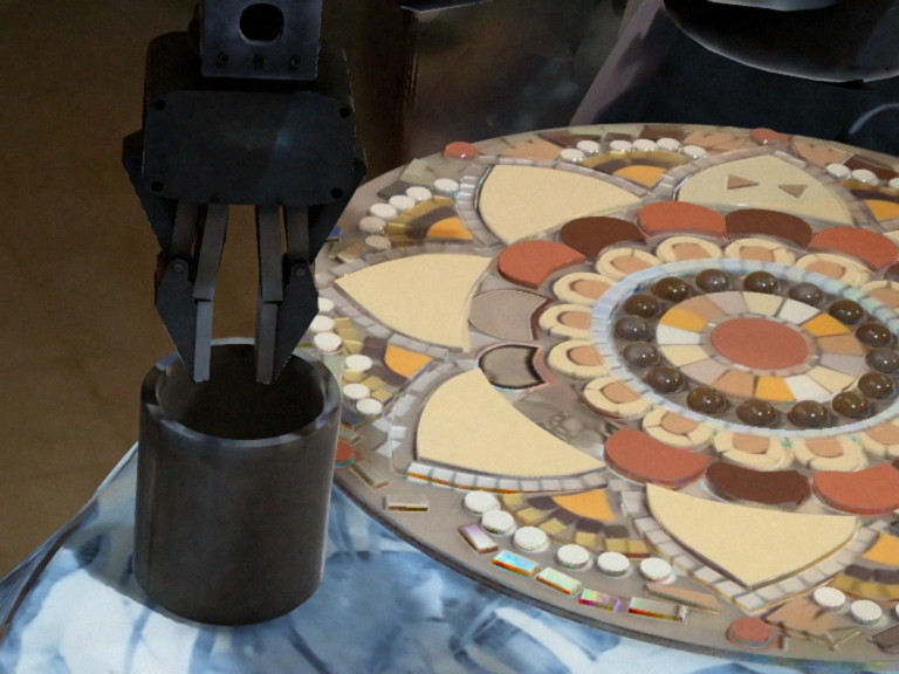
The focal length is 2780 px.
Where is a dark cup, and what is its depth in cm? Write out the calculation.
Location: (256, 561)
Edge pixels: (229, 625), (244, 337)
Size in pixels = √((244 - 229)² + (625 - 337)²) = 288 px
Physical size ≈ 12.1 cm
Distance = focal length · physical size / size in pixels = 2780 · 12.1 / 288 = 116.8 cm
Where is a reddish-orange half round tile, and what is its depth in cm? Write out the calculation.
Location: (671, 467)
Edge pixels: (604, 444), (696, 477)
Size in pixels = √((696 - 604)² + (477 - 444)²) = 98 px
Physical size ≈ 4.6 cm
Distance = focal length · physical size / size in pixels = 2780 · 4.6 / 98 = 130.5 cm
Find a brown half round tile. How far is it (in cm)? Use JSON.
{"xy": [596, 234], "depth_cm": 145.2}
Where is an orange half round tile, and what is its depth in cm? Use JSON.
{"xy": [534, 267], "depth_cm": 141.7}
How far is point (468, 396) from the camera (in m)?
1.31
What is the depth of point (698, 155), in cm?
154.0
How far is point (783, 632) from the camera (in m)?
1.18
